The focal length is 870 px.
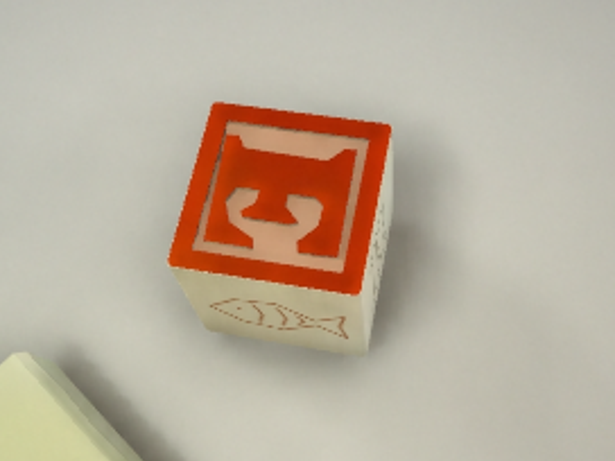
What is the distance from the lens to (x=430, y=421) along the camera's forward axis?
5.87 inches

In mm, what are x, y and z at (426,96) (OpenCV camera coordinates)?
(24, -27, 176)

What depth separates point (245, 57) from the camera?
18.3cm

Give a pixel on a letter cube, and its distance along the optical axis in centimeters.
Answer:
[315, 224], 13.3 centimeters

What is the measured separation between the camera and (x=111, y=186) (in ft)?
0.57

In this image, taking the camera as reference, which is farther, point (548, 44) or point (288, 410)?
point (548, 44)

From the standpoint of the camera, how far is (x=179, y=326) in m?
0.16

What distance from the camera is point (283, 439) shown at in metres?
0.15

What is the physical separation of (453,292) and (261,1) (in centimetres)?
7.7

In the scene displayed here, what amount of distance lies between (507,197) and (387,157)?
0.04 metres

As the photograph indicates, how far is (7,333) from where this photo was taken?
161 mm

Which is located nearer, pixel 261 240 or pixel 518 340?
pixel 261 240

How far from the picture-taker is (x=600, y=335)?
15.3cm

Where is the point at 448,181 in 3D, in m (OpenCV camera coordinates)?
(0.027, -0.009, 0.168)

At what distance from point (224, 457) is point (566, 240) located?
7.3 centimetres

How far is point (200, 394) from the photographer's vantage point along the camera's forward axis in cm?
15.4

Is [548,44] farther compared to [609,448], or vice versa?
[548,44]
